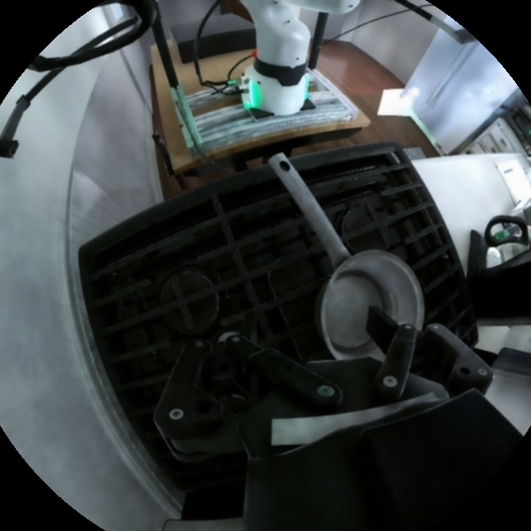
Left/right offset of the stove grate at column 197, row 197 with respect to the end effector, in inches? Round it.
left 6 inches
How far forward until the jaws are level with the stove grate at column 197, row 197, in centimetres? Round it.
19 centimetres
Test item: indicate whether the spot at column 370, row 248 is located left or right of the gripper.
right
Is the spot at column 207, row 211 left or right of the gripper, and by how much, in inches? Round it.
left 6 inches
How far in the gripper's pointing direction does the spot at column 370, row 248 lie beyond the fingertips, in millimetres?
218 millimetres
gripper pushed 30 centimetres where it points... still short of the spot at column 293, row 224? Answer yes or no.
no
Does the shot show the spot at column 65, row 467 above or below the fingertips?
below
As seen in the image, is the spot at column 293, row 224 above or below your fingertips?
above
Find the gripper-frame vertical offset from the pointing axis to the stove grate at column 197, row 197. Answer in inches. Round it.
up 5 inches
